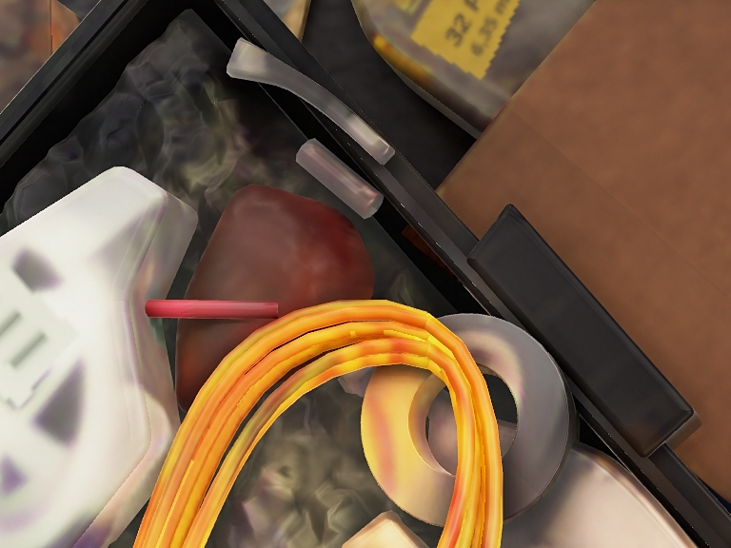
What's the distance to the whitish grey curved strip at (239, 68) from the camera position? [mm]
The depth is 346 mm.
What's the distance to the surface at (386, 295) from the camera position? [mm]
The depth is 341 mm.
What's the distance to the surface at (539, 370) from the camera position? [mm]
The depth is 302 mm.
What's the distance to the surface at (29, 460) from the camera position? [mm]
The depth is 315 mm.
What's the distance to the surface at (633, 274) from the camera position? [mm]
The depth is 347 mm.
What's the distance to the surface at (124, 175) from the camera position? [mm]
The depth is 325 mm.
Find the depth of the surface at (137, 479). [mm]
It's 314 mm away.
